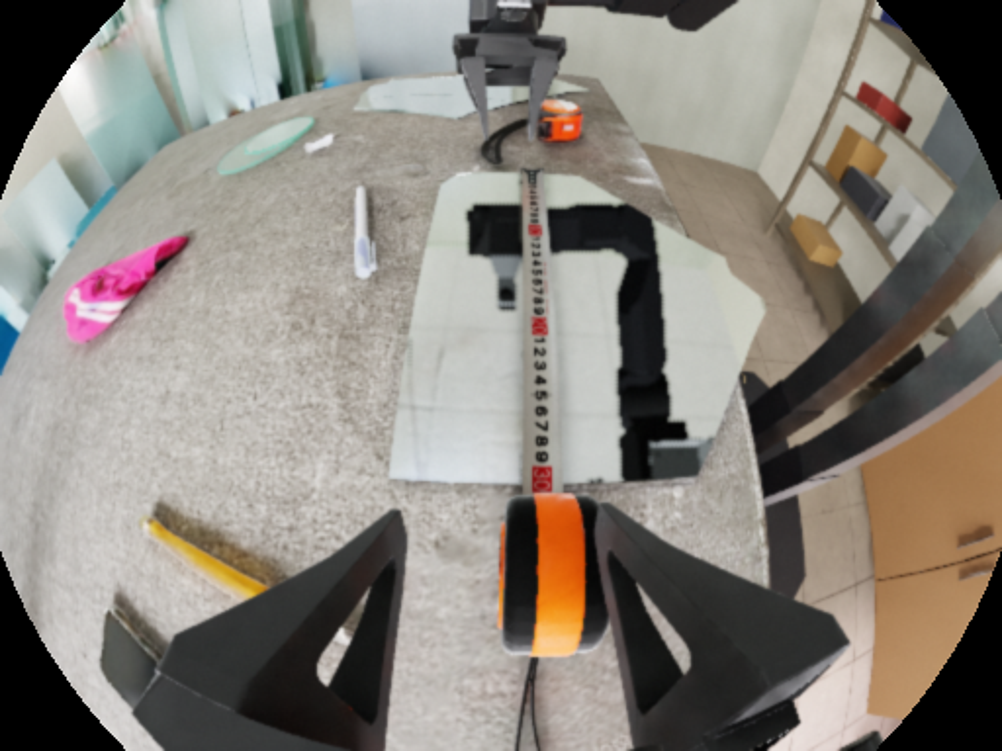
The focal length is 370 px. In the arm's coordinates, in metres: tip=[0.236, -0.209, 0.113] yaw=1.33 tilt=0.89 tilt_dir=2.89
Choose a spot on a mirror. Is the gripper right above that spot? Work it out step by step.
Mirror: pixel (633, 392)
Spot straight below the gripper: (499, 540)
Error right in the image ≈ 0.083 m
Error up in the image ≈ 0.080 m
Image right, in the arm's axes = (cos(yaw), sin(yaw)) = (cos(1.33), sin(1.33)) = (0.238, 0.971)
Image up, in the arm's axes = (-sin(yaw), cos(yaw)) = (-0.971, 0.238)
Move = error right * image right + error up * image up = 0.083 * (0.238, 0.971) + 0.080 * (-0.971, 0.238) = (-0.058, 0.100) m
Goal = tip + move = (0.236, -0.209) + (-0.058, 0.100) = (0.178, -0.109) m
Length of the move = sqrt((-0.058)^2 + 0.100^2) = 0.116 m
Lined up (within 0.02 m)? 0.116 >= 0.02, so no
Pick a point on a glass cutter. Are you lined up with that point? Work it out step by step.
Glass cutter: pixel (200, 560)
Spot straight below the gripper: (499, 540)
Error right in the image ≈ -0.177 m
Error up in the image ≈ -0.031 m
Image right, in the arm's axes = (cos(yaw), sin(yaw)) = (cos(1.33), sin(1.33)) = (0.238, 0.971)
Image up, in the arm's axes = (-sin(yaw), cos(yaw)) = (-0.971, 0.238)
Move = error right * image right + error up * image up = -0.177 * (0.238, 0.971) + (-0.031) * (-0.971, 0.238) = (-0.012, -0.179) m
Goal = tip + move = (0.236, -0.209) + (-0.012, -0.179) = (0.224, -0.388) m
Length of the move = sqrt((-0.012)^2 + (-0.179)^2) = 0.179 m
Lined up (within 0.02 m)? 0.179 >= 0.02, so no
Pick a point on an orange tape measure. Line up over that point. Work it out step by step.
Orange tape measure: pixel (552, 114)
Spot straight below the gripper: (499, 540)
Error right in the image ≈ 0.075 m
Error up in the image ≈ 0.421 m
Image right, in the arm's axes = (cos(yaw), sin(yaw)) = (cos(1.33), sin(1.33)) = (0.238, 0.971)
Image up, in the arm's axes = (-sin(yaw), cos(yaw)) = (-0.971, 0.238)
Move = error right * image right + error up * image up = 0.075 * (0.238, 0.971) + 0.421 * (-0.971, 0.238) = (-0.391, 0.173) m
Goal = tip + move = (0.236, -0.209) + (-0.391, 0.173) = (-0.155, -0.036) m
Length of the move = sqrt((-0.391)^2 + 0.173^2) = 0.428 m
Lined up to begin with (within 0.02 m)? 0.428 >= 0.02, so no
